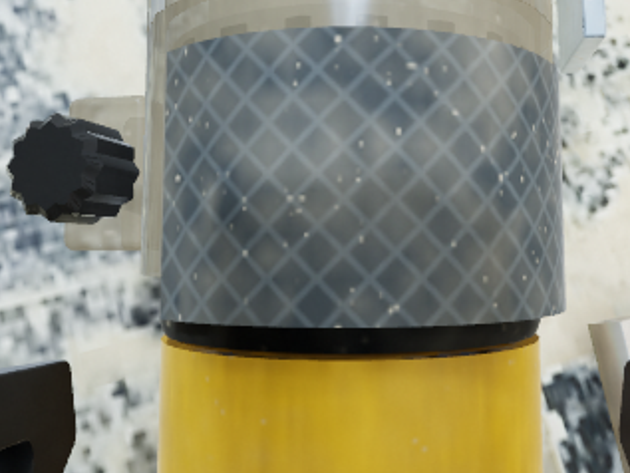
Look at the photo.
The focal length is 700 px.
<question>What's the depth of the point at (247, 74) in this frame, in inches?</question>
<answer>3.8 in.</answer>
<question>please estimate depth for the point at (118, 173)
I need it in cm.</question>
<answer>11.2 cm.</answer>
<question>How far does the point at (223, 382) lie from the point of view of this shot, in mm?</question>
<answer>102 mm.</answer>
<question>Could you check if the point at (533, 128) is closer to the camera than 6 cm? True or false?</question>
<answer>False.</answer>
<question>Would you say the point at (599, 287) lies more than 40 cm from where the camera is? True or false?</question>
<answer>False.</answer>
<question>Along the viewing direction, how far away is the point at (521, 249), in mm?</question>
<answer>100 mm.</answer>
